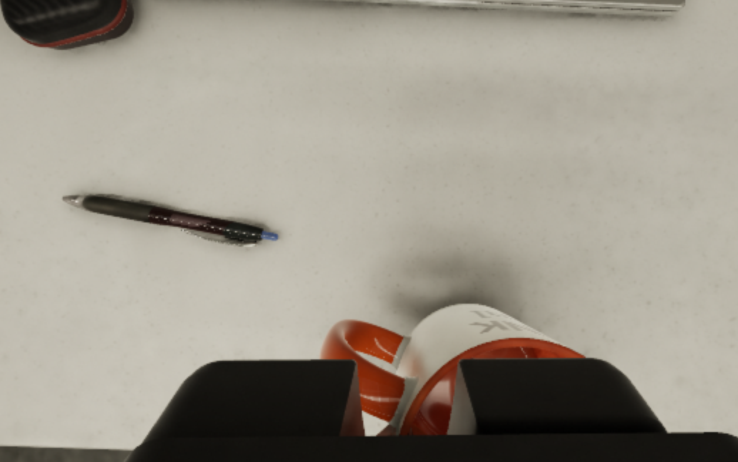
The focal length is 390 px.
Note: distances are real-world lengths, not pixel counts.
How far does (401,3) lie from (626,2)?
0.145 meters

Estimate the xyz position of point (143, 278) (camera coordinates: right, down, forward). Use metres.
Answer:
(-0.144, 0.029, 0.275)

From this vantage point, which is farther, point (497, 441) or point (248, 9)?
point (248, 9)

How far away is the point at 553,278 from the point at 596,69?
0.146 meters

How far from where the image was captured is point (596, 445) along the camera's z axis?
0.116 ft

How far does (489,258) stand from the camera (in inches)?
9.95

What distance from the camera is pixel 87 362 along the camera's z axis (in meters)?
0.277

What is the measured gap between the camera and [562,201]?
249mm

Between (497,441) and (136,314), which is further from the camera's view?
(136,314)

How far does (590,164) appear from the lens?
0.247m

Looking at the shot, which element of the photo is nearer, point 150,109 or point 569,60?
point 569,60

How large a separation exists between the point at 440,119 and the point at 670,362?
21.5cm

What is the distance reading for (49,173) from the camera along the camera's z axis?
0.930 ft

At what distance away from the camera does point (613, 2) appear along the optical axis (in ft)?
0.749

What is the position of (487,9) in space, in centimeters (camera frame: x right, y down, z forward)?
(8.5, -15.5, 25.6)

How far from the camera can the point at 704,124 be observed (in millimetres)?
240

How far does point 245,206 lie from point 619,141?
0.253 metres
